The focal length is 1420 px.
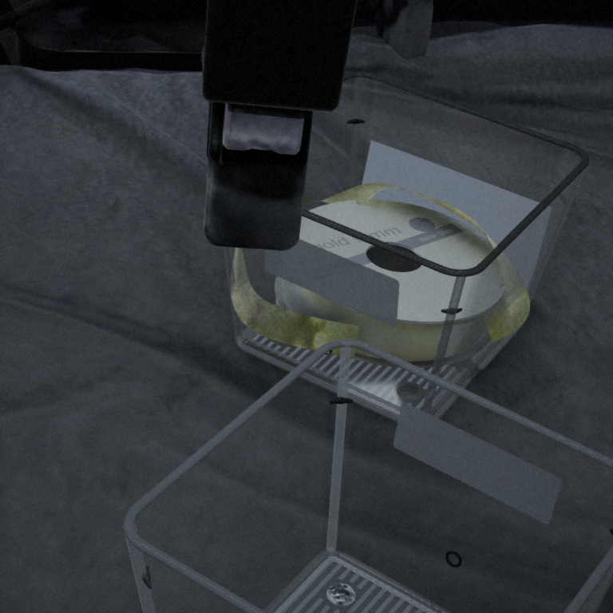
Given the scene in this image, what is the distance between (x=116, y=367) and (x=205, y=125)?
18.1cm

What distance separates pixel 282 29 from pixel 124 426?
23.4cm

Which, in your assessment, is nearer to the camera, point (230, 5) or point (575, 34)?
point (230, 5)

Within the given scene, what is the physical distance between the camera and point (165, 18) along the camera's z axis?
734 millimetres

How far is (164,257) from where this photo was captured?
0.554m

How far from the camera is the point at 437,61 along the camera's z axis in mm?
695

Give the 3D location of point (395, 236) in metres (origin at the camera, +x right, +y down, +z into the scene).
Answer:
(0.033, -0.026, 0.518)

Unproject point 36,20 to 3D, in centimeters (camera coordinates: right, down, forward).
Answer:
(-13.7, -14.6, 72.0)

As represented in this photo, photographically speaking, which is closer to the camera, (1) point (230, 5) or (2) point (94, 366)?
(1) point (230, 5)

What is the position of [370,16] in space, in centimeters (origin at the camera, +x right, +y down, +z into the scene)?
(3.4, -15.5, 75.7)

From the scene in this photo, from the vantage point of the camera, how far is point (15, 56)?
224.9 cm

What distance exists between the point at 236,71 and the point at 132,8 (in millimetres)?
489

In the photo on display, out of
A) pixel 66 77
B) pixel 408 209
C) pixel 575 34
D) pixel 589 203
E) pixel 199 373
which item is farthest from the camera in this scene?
pixel 575 34

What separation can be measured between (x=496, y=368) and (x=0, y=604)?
0.663 feet

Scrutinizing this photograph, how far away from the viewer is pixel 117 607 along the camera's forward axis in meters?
0.414

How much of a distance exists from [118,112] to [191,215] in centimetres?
7.9

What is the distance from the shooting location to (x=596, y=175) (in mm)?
640

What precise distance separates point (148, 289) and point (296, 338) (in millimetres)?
84

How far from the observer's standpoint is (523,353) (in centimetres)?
52.8

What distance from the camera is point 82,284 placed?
1.780 feet

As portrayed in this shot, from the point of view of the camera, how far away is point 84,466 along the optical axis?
460 mm

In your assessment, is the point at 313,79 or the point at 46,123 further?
the point at 46,123

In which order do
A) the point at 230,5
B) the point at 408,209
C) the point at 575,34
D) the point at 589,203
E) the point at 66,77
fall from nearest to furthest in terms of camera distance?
the point at 230,5, the point at 408,209, the point at 589,203, the point at 66,77, the point at 575,34
